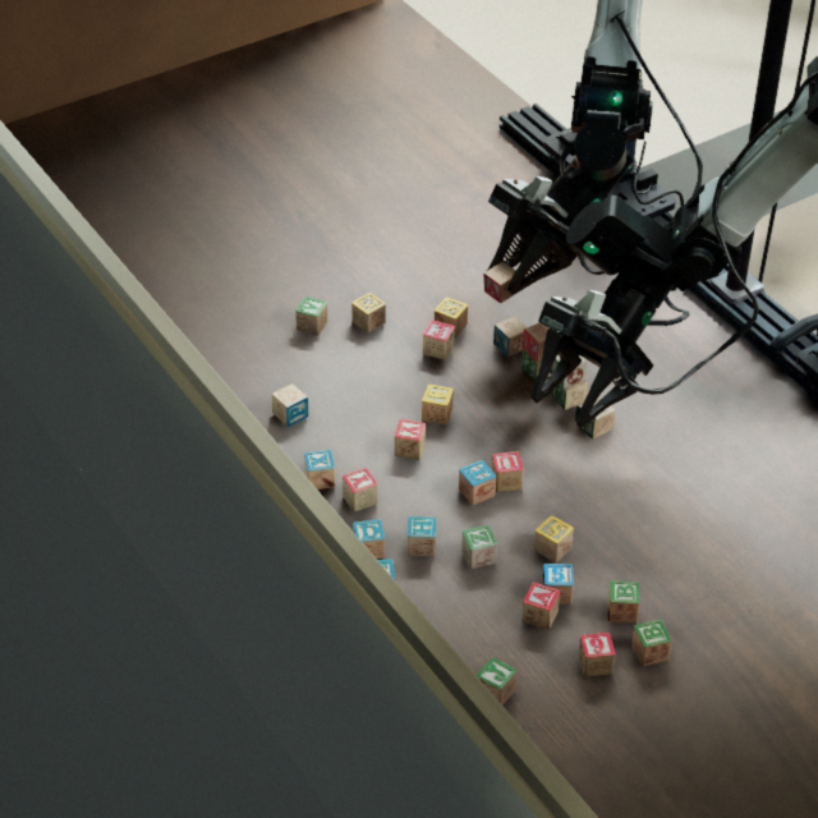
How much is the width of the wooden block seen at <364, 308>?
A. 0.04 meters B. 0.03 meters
A. 0.04 meters
